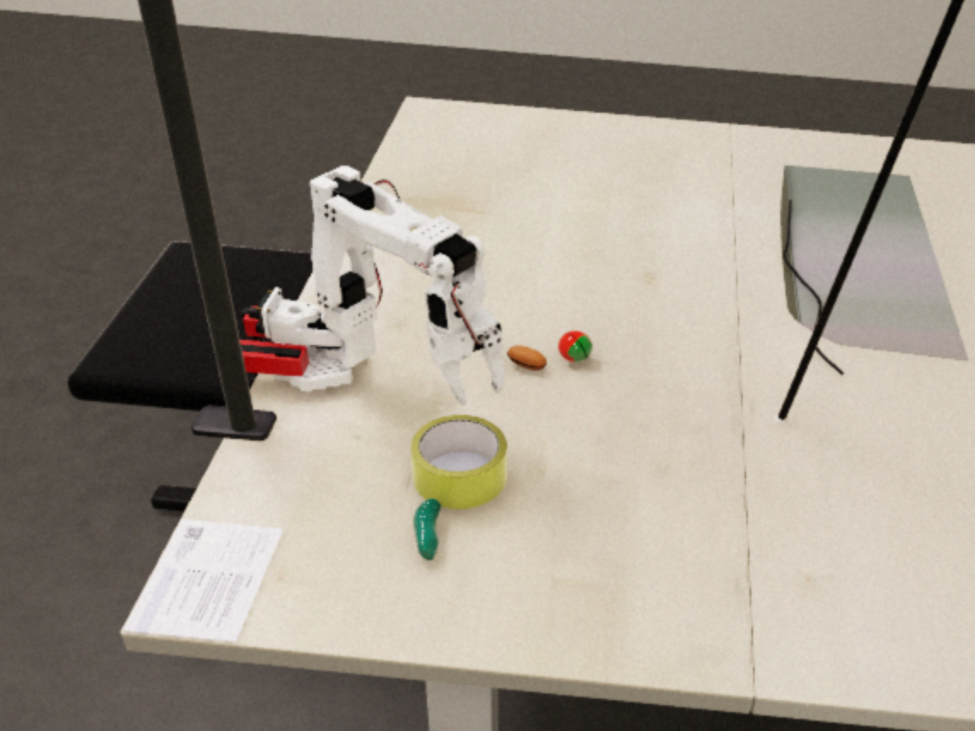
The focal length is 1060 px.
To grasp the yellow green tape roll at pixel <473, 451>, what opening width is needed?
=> 10cm
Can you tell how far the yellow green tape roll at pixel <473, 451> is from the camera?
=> 115cm
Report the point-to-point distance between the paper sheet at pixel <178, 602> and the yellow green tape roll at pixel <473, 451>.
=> 34cm
